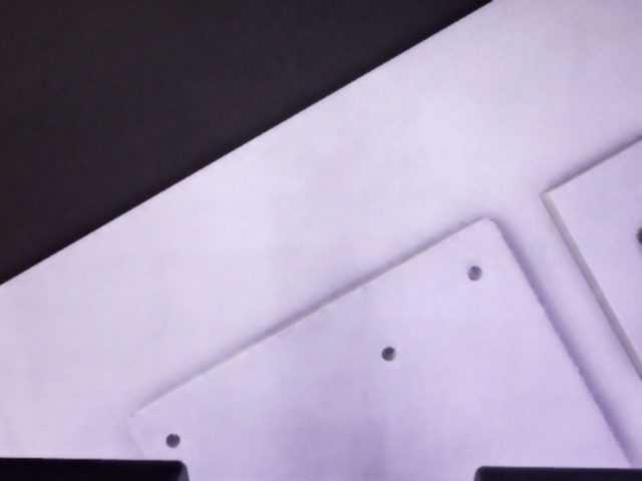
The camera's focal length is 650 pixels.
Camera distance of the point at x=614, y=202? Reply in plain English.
From the lens, the point at x=614, y=202 is about 6.5 in away.
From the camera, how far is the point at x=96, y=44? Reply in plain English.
The estimated depth of the point at x=96, y=44 from the camera is 7.1 in.
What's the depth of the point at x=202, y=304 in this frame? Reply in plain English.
In this image, the depth of the point at x=202, y=304 is roughly 7.0 in.
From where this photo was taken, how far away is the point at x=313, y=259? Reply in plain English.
The point at x=313, y=259 lies at roughly 6.9 in from the camera.
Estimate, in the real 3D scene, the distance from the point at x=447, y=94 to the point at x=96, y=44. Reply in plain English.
Measured in 3D, the distance from the point at x=447, y=94 to the point at x=96, y=44 is 3.8 in.
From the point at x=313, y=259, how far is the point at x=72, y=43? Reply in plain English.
A string stretched from the point at x=313, y=259 to the point at x=72, y=43 would measure 3.5 in.
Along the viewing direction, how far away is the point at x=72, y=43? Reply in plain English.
The point at x=72, y=43 appears at a camera distance of 7.1 in.
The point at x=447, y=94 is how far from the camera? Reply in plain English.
Judging by eye, the point at x=447, y=94 is 6.8 in from the camera.
